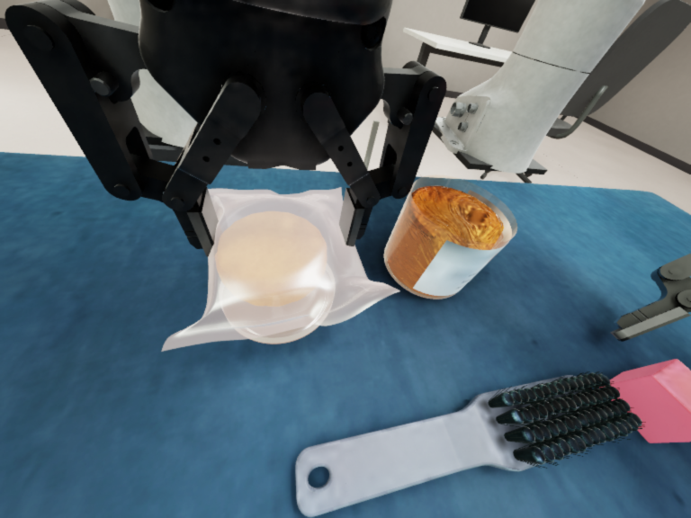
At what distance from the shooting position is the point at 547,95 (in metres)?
0.330

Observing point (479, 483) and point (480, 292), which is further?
point (480, 292)

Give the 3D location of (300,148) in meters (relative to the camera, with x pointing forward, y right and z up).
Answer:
(0.103, -0.020, 0.049)

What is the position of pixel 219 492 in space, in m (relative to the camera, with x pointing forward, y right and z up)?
(0.110, -0.060, -0.112)

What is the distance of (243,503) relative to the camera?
0.357 feet

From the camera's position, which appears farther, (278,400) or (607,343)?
(607,343)

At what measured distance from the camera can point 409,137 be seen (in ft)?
0.360

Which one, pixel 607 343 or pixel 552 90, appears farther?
pixel 552 90

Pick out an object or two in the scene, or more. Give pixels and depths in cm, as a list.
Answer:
- bagged food (256, 254): 13.2 cm
- clear snack tub (429, 221): 15.2 cm

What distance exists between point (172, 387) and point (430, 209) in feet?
0.662

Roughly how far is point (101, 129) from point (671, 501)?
1.123 feet

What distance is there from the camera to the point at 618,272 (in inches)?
10.75

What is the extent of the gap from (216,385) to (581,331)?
0.981 ft

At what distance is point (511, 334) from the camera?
194mm

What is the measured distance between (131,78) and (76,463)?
16.9 centimetres

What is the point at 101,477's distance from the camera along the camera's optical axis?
0.107m

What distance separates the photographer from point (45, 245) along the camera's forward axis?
176mm

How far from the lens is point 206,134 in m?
0.085
